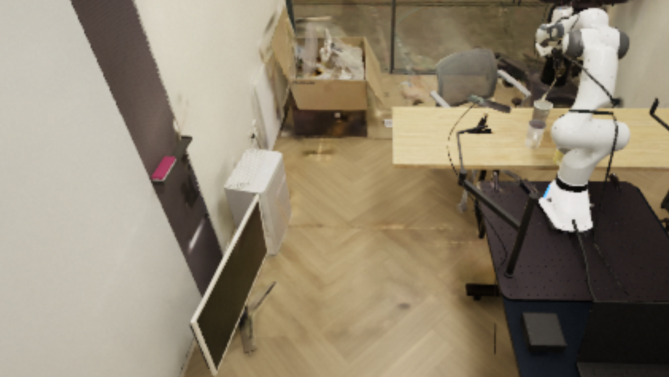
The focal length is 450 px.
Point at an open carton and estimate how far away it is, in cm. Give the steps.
Position in the image: (347, 62)
Edge pixels: (327, 30), (327, 136)
Apparent size = 136 - 30 = 106 px
Real size ≈ 83.1 cm
Depth = focal length × real size / apparent size = 450 × 83.1 / 106 = 352.8 cm
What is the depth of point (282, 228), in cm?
263.4
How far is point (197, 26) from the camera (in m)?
2.141
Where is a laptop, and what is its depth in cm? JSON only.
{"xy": [642, 345], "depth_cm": 126.5}
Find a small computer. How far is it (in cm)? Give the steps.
Position in the image: (550, 333)
Edge pixels: (523, 332), (562, 332)
Apparent size = 562 - 523 = 39 px
Real size ≈ 11.5 cm
Depth = focal length × real size / apparent size = 450 × 11.5 / 39 = 132.7 cm
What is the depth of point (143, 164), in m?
1.677
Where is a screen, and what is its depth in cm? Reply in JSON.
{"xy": [229, 299], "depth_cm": 201.2}
